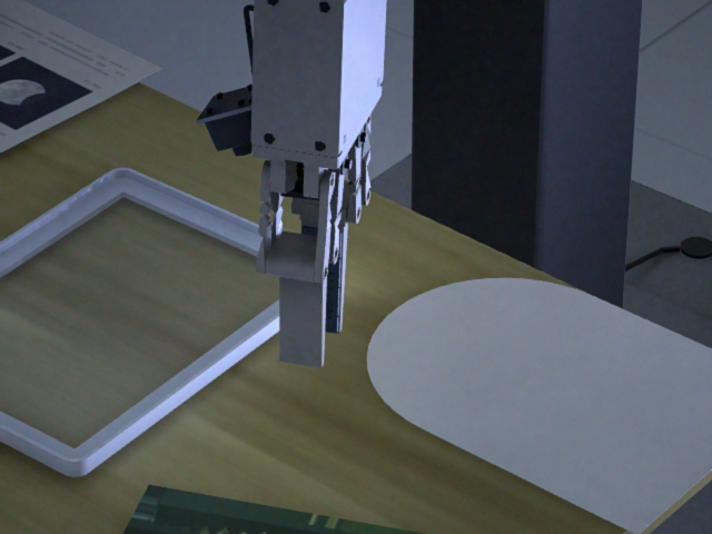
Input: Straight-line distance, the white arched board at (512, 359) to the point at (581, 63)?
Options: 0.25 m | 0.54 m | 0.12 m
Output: 0.54 m
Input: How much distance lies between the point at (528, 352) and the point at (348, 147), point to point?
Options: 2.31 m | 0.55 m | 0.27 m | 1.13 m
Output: 0.27 m
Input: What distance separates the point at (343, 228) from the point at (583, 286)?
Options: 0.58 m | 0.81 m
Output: 0.81 m
